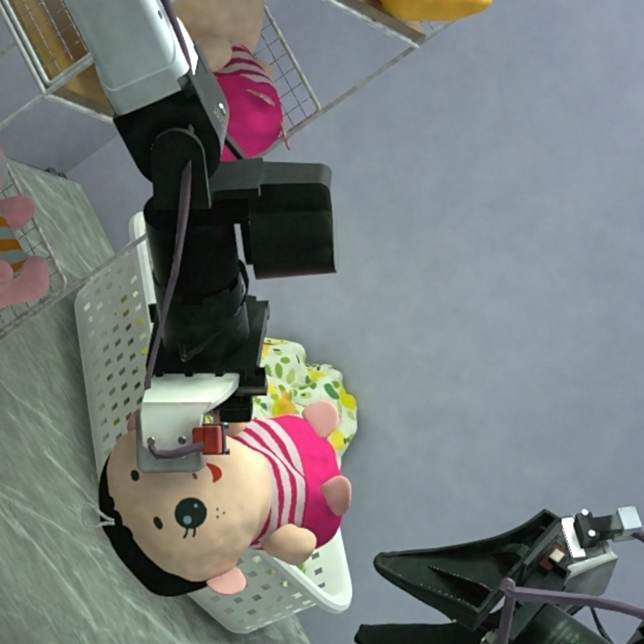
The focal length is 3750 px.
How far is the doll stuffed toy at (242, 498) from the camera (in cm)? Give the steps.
Physical size ≈ 18.3 cm
Edge pixels: (83, 506), (350, 494)
Size in pixels = √((350 - 83)² + (506 - 494)²) = 267 px
Distance = focal length × physical size / size in pixels = 3750 × 18.3 / 267 = 257.0 cm
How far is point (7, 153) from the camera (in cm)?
316.5
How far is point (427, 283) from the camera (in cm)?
307.4
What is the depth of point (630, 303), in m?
2.99
